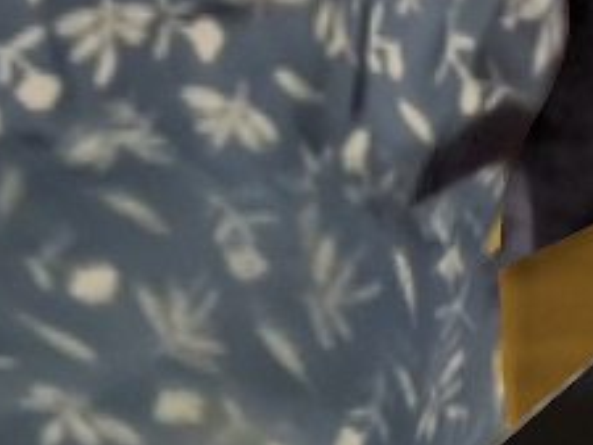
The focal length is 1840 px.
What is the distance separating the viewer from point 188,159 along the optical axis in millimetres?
276

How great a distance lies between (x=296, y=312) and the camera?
279 millimetres

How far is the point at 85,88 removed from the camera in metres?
0.269

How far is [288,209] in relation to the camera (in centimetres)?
28.0

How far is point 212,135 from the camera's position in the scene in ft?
0.904

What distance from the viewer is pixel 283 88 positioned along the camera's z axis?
0.279 meters

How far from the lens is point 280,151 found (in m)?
0.279

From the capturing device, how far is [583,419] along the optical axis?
19mm

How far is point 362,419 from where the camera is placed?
0.283 m
